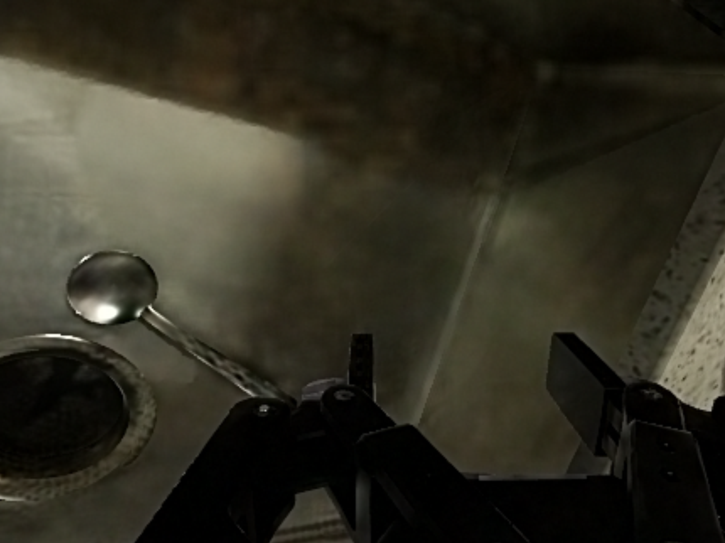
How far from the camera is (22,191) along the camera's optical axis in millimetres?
231

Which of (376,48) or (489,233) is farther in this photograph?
(489,233)

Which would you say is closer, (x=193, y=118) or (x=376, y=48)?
(x=193, y=118)

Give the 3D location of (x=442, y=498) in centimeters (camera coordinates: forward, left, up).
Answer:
(7.9, -1.3, -3.7)

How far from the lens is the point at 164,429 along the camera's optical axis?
12.11 inches

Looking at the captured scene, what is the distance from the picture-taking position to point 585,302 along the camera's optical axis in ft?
0.94

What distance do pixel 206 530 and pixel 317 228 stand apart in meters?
0.24

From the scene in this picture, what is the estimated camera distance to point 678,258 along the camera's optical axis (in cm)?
24.1

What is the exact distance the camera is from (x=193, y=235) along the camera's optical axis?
273 mm

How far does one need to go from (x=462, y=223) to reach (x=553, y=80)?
10.9 cm

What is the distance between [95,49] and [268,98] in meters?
0.08

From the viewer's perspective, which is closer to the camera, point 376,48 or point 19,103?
point 19,103

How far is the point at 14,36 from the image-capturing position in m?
0.21

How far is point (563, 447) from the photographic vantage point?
0.29m

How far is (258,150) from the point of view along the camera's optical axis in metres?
0.27

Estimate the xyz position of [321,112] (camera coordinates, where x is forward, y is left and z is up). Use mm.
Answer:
(279, 23, 88)

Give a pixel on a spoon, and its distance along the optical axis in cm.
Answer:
(123, 280), 26.1 cm

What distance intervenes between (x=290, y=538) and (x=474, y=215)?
0.29 m
